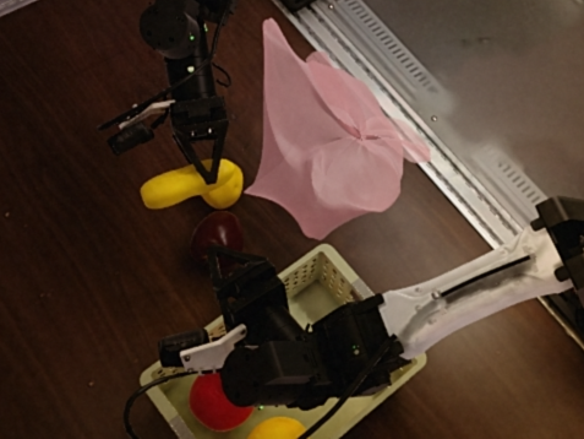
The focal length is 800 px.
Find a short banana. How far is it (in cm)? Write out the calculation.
Location: (175, 188)
Edges: (142, 198), (233, 166)
Size in pixels = sqrt((233 - 142)**2 + (198 - 166)**2) = 96 px
Actual size ~ 11.7 cm
Depth = focal length * actual size / size in pixels = 800 * 11.7 / 96 = 97.5 cm
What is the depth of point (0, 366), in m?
1.040
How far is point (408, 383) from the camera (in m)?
1.090
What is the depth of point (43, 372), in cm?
104.2
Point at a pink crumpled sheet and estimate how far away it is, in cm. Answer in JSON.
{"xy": [301, 166], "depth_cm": 109.2}
